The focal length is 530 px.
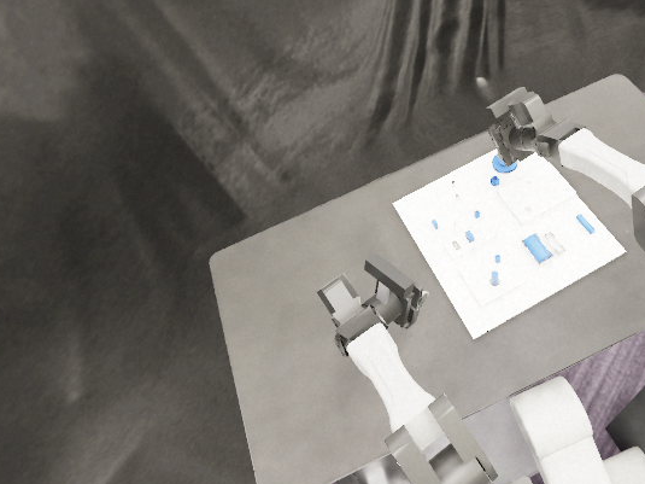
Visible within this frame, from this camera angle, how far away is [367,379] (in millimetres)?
1155

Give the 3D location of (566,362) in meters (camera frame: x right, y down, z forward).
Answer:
(0.484, 0.239, 1.048)

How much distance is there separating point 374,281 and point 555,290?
39.9cm

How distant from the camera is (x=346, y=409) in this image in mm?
1141

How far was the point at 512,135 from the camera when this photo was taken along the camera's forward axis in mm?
1081

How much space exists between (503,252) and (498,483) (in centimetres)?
44.6

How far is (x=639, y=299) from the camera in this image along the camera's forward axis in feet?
3.453

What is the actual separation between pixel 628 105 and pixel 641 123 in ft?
0.212

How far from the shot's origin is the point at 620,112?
4.090 feet

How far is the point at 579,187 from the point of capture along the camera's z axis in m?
1.194

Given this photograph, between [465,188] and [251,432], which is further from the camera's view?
[465,188]

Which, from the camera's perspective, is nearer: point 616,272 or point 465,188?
point 616,272

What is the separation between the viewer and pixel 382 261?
0.924 metres

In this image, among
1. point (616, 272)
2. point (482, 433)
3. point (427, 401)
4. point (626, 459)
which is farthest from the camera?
point (482, 433)

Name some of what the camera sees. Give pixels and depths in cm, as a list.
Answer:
- white task board [545, 197]: 118.8 cm

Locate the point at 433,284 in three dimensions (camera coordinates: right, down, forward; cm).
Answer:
(25.1, 9.3, 120.0)

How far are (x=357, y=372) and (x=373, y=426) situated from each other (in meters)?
0.110

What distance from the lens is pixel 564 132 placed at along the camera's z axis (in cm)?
92.6
